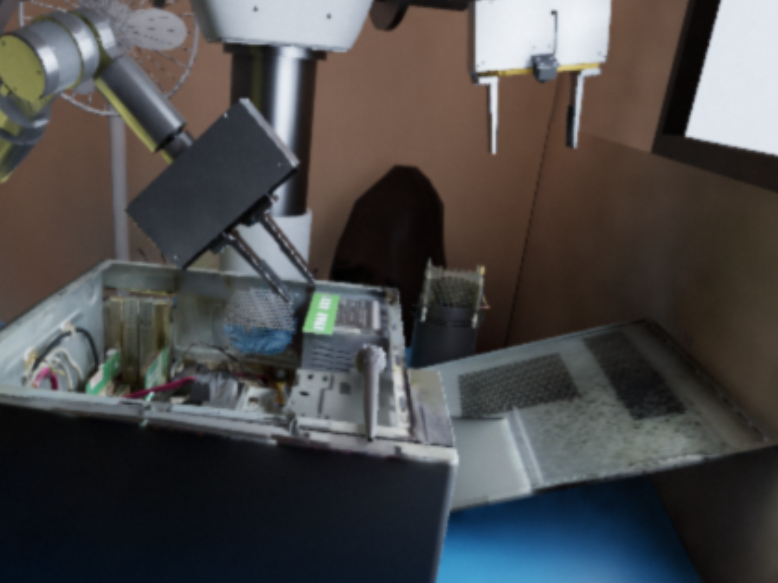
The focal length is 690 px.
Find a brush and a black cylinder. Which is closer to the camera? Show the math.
Brush: at (370, 357), depth ≈ 58.7 cm
Black cylinder: at (442, 331), depth ≈ 99.1 cm
Depths: 58.7 < 99.1
Answer: brush
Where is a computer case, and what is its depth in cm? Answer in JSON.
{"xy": [177, 476], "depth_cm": 47.3}
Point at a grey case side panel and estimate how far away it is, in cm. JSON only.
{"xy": [498, 418], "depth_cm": 77.6}
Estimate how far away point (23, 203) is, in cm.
219.8
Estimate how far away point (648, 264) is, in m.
0.953
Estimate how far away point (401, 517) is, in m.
0.472
